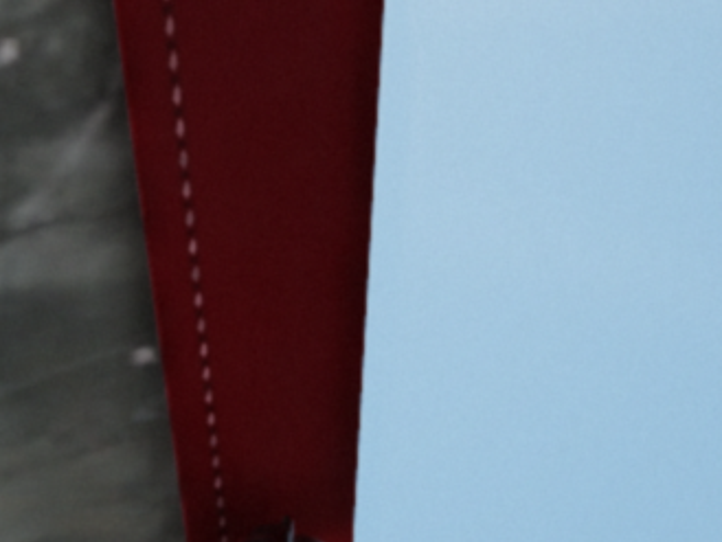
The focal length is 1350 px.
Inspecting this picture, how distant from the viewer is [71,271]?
0.397ft

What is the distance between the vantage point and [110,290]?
12.4 centimetres

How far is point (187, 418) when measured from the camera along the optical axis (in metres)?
0.133

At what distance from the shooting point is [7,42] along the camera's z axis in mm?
106

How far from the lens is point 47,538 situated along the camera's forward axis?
14.0cm

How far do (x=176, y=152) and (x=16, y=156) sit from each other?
1.3 centimetres

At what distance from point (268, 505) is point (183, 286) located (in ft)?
0.110

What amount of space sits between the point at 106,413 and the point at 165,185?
0.094 feet

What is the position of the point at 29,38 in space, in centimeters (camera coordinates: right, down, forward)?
(-2.6, -1.8, 10.6)

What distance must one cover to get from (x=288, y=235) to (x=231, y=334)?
12 millimetres

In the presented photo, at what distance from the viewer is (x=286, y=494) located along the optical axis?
14.5cm

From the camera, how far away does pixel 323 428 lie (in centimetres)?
14.1

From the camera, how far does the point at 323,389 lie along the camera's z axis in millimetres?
137

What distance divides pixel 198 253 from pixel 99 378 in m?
0.018

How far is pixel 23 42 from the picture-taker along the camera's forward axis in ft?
0.348

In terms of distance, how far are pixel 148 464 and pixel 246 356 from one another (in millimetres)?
18

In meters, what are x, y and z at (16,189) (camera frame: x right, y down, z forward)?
(-0.029, -0.007, 0.114)

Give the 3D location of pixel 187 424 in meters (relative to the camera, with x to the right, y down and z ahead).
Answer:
(-0.017, 0.015, 0.134)
